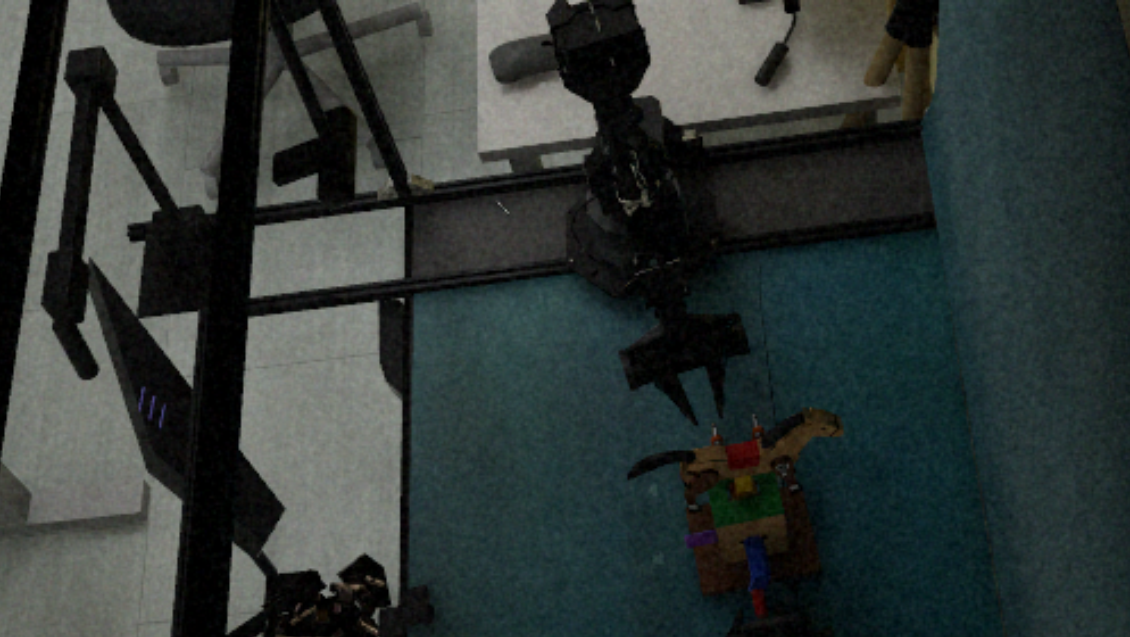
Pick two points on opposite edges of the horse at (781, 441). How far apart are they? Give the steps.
True span ~ 18.7 cm
Opposite edges: (682, 479), (840, 420)
Span in the image = sqrt((840 - 682)**2 + (479 - 420)**2) = 169 px
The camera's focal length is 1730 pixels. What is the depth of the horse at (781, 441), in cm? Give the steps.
Distance = focal length * true span / span in the image = 1730 * 18.7 / 169 = 191.4 cm
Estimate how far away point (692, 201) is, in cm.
231.3
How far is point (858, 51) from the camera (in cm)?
243.5
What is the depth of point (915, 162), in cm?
232.8
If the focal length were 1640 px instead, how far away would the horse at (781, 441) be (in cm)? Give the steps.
Distance = focal length * true span / span in the image = 1640 * 18.7 / 169 = 181.5 cm
